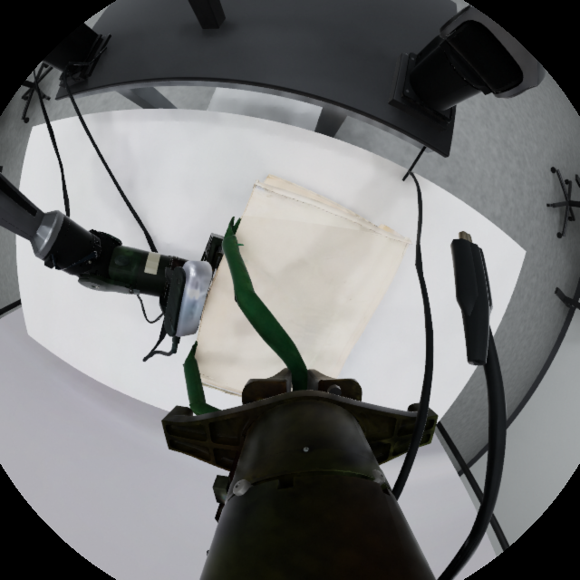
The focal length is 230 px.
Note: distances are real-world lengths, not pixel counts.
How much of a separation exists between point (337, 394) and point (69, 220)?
29.7 cm

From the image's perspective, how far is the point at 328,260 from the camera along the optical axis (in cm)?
27.7

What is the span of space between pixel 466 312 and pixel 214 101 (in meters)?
1.026

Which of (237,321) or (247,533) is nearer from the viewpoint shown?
(247,533)

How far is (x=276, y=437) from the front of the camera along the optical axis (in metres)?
0.068

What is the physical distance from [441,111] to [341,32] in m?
0.193

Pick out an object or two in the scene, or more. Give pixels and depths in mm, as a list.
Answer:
- cream bag (274, 292): 276 mm

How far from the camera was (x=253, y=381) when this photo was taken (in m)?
0.116

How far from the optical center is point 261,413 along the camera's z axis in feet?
0.303

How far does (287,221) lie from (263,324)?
0.123 metres

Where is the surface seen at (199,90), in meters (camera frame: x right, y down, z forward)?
(-0.468, -1.037, 0.828)

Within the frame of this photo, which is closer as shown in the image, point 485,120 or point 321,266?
point 321,266

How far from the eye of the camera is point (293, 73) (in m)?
0.215

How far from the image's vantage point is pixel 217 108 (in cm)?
67.7

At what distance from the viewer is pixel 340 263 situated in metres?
0.285

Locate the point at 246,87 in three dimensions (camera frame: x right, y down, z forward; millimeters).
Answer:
(-66, -303, 251)

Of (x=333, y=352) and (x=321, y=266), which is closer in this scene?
(x=321, y=266)

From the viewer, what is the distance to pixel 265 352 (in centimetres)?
29.6
